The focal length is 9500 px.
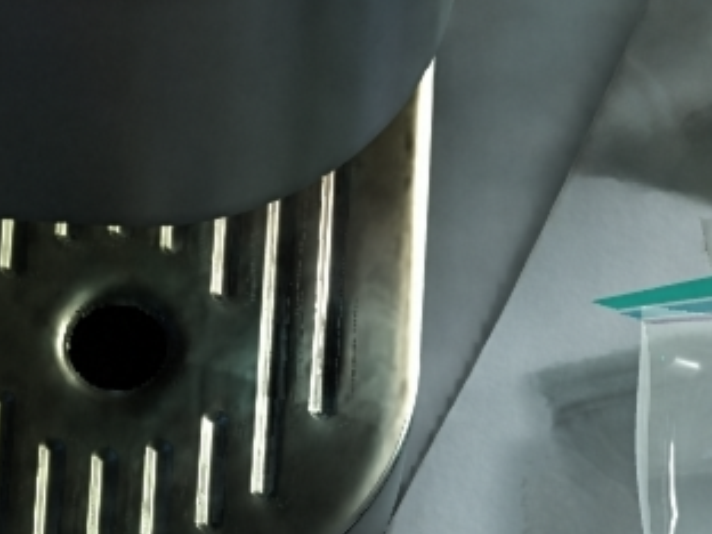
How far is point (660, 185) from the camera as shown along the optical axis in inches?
76.74

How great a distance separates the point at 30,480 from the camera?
186.6cm

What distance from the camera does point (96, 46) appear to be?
65.18 inches

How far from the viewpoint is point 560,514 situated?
191.4 centimetres

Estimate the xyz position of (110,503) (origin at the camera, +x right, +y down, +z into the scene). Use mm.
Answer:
(-48, 46, 1866)

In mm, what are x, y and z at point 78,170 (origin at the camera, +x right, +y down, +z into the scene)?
(-49, -17, 1695)

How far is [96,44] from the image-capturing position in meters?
1.655

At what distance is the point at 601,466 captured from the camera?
191.9 cm

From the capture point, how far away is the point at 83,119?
167.9cm

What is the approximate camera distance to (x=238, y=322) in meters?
1.885

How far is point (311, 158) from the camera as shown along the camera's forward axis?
1.710 metres
